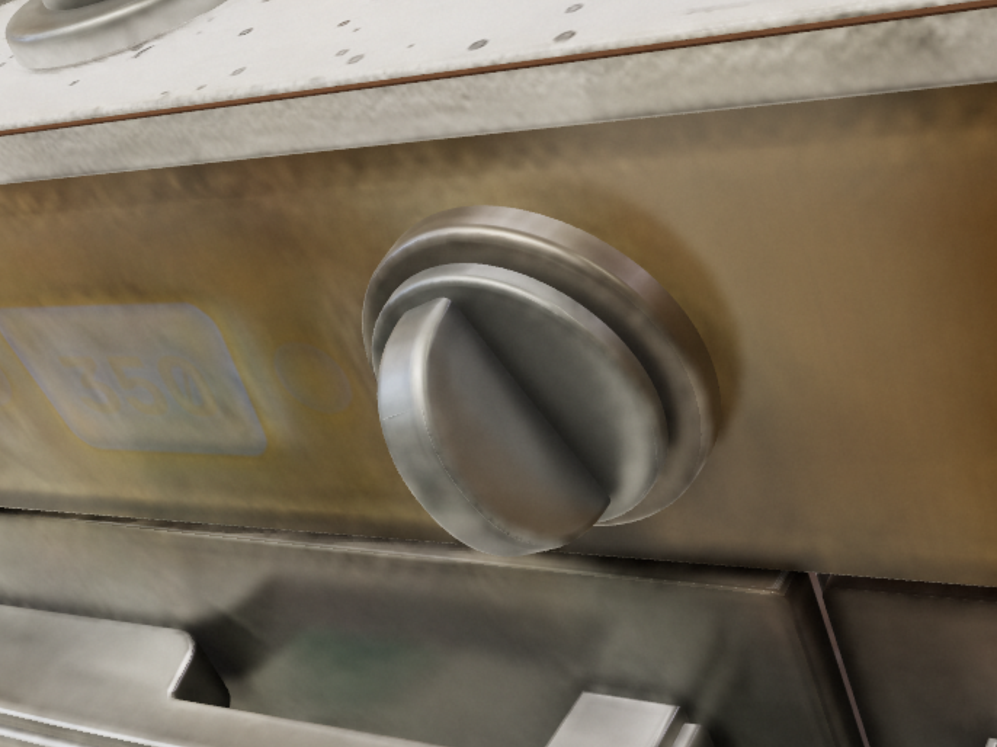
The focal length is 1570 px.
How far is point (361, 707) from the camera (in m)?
0.348
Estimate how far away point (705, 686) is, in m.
0.281
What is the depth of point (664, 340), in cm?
22.4
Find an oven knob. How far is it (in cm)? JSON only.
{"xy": [462, 356], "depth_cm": 23.0}
